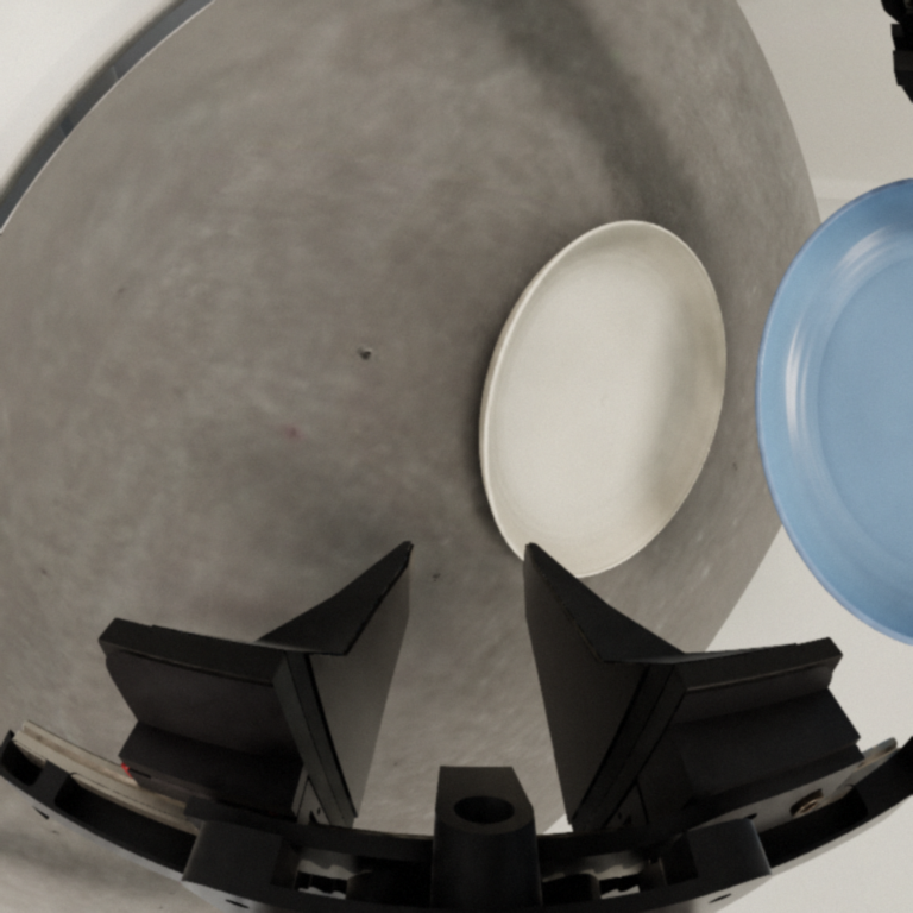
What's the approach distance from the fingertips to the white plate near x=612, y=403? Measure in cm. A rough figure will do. Looks like 14 centimeters.
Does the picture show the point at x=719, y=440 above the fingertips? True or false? True.
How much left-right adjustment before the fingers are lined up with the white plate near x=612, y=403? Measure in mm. It's 84 millimeters right.
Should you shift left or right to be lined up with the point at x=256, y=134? Left for the point at x=256, y=134.
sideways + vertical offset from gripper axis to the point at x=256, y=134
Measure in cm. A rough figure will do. To center the point at x=256, y=134 on the tool axis, the gripper moves 8 centimeters left and 14 centimeters up.
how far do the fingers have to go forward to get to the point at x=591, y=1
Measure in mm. About 138 millimeters.
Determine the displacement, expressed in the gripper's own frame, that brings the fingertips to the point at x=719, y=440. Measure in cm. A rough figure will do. You'd move 22 centimeters right, 4 centimeters down and 23 centimeters forward.
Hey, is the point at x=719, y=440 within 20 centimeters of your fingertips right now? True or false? false
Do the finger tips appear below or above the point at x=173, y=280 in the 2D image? The finger tips appear below the point at x=173, y=280 in the 2D image.
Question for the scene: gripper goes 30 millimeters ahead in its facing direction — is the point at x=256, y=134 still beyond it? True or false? true
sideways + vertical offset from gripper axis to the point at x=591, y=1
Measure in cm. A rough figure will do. The alignment correction needed for the point at x=591, y=1 in gripper coordinates is 7 centimeters right and 26 centimeters up.
